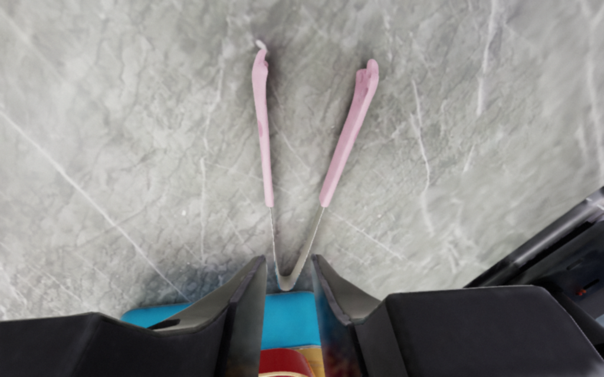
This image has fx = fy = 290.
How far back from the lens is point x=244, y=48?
17.4 cm

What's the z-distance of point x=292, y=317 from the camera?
24.1 cm

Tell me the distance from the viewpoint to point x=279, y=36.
17.3 cm

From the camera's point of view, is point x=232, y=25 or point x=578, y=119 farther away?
point x=578, y=119

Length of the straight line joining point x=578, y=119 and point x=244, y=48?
24.6 cm

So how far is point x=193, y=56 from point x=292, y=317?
20.6 cm

